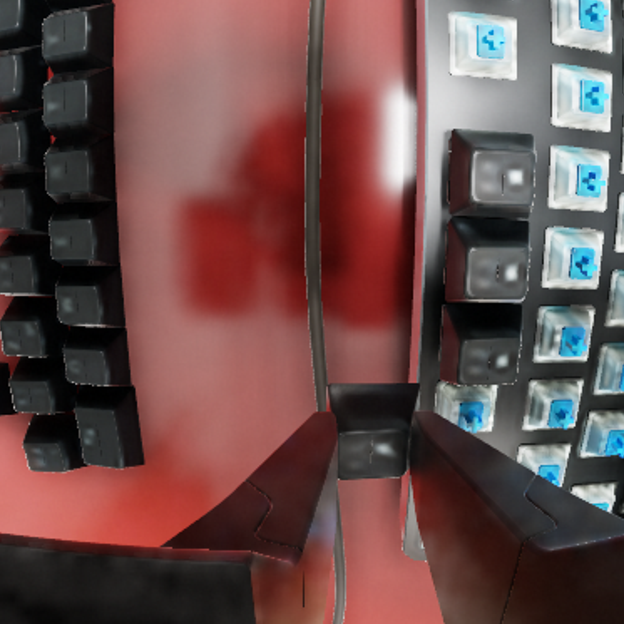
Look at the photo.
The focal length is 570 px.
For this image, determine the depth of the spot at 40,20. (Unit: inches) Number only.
5.1
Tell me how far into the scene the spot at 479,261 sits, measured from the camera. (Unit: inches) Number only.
4.3
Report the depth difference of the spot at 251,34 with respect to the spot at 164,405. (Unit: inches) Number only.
-1.3
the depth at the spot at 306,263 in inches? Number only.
5.7
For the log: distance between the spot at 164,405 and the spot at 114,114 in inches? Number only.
3.3
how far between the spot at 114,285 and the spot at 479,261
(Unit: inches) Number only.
3.8
